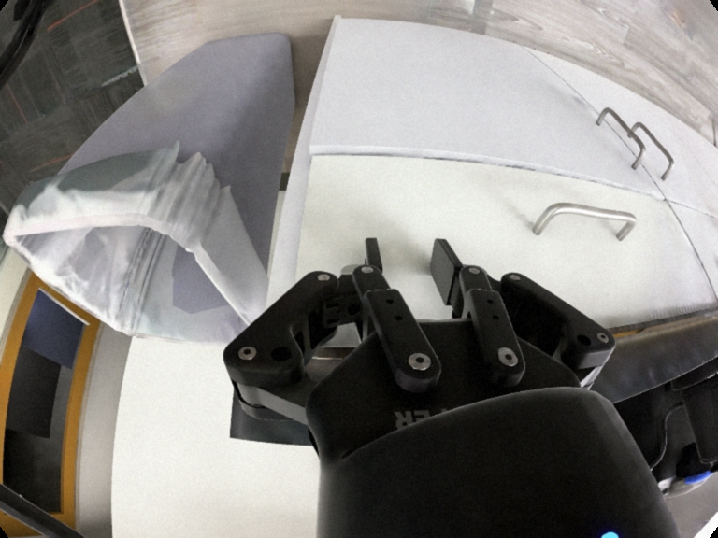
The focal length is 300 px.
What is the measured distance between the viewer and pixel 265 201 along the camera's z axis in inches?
20.91

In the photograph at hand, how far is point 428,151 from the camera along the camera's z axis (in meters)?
0.236

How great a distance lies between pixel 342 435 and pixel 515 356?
0.165ft

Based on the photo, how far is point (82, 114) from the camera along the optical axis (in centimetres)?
72.8

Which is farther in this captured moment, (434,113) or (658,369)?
(434,113)

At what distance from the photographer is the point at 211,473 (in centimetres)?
57.0

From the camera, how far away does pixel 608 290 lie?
172 mm

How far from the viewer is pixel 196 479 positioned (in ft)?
1.820

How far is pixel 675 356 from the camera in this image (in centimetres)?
13.0

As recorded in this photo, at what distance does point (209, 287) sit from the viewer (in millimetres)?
568

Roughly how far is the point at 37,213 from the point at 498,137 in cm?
52.8

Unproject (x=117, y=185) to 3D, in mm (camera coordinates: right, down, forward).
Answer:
(-235, -81, 223)

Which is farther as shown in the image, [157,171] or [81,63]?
[81,63]

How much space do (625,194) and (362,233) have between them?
304mm

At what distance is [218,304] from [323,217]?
0.449 metres

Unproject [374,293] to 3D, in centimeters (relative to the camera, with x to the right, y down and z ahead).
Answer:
(0.5, 0.8, 10.0)

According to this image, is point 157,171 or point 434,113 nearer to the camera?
point 157,171

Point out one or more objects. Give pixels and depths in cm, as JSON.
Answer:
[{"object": "trash bin", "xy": [188, 233], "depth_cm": 24.1}]
